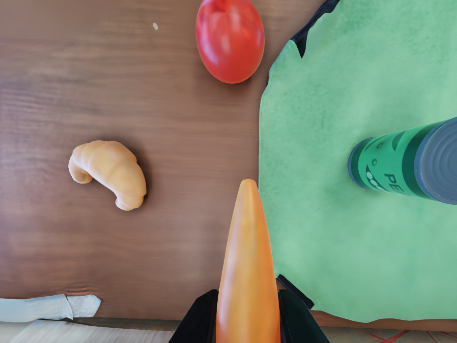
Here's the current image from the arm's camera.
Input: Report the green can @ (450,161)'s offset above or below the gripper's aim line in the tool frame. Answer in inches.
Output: 2.9 up
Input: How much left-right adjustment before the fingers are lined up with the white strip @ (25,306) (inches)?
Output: 8.4 left
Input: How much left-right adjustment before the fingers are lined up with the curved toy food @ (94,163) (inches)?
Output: 4.3 left
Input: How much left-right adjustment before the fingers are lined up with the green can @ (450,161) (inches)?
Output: 4.0 right
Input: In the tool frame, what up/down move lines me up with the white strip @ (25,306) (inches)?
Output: 2.4 down
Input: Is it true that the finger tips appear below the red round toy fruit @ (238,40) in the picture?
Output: yes
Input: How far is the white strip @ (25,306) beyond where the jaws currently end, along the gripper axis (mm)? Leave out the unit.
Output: 65
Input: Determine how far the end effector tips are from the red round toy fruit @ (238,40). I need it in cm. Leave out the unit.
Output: 14.7
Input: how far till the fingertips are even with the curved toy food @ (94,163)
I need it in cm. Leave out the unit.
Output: 4.4
